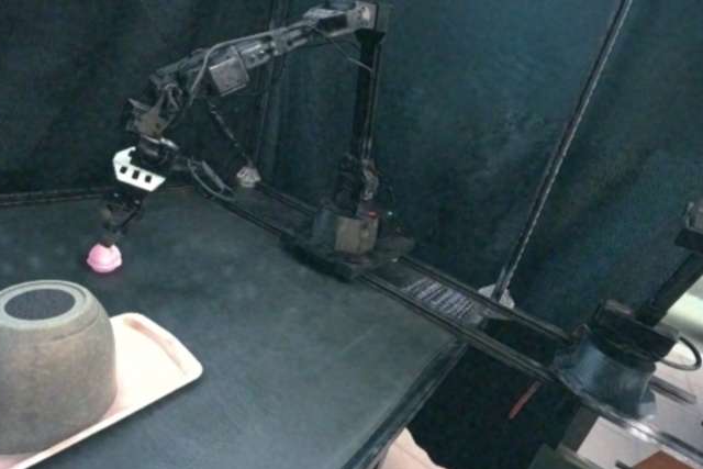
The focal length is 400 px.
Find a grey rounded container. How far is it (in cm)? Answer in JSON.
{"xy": [54, 359], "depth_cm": 33.2}
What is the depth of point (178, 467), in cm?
37.0
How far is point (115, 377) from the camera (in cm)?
40.7
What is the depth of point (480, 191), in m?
0.897
